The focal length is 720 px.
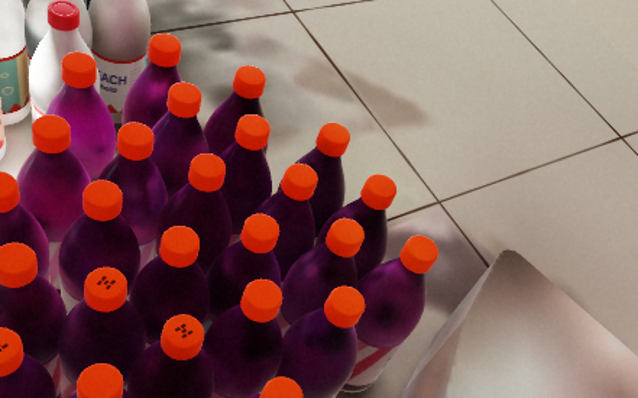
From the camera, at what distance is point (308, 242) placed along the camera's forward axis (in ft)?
2.21

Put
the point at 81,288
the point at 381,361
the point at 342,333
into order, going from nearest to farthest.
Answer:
the point at 342,333, the point at 81,288, the point at 381,361

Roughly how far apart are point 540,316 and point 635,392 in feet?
0.36

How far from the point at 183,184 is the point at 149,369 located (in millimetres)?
216

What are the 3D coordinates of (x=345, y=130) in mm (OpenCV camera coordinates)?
(25, -63, 679)

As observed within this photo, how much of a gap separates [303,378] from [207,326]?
0.384ft

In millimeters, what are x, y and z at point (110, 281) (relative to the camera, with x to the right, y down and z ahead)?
(-151, 60, 526)

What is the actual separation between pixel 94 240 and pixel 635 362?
50.4cm

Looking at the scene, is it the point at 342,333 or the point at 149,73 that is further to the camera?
the point at 149,73

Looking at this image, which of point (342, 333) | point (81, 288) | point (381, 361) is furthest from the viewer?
point (381, 361)

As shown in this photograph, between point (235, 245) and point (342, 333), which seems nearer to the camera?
point (342, 333)

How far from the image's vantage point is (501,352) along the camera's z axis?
64.2cm

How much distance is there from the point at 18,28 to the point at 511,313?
1.918ft

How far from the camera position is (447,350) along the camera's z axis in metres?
0.66

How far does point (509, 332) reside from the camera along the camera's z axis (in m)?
0.66

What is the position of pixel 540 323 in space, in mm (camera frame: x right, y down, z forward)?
(210, 118, 673)

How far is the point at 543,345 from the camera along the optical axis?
65.8 centimetres

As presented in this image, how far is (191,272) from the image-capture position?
0.58m

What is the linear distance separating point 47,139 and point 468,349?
400mm

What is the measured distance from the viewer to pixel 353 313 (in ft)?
1.82

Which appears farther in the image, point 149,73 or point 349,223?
point 149,73

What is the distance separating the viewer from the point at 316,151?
689mm

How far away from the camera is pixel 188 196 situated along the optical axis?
0.63 meters
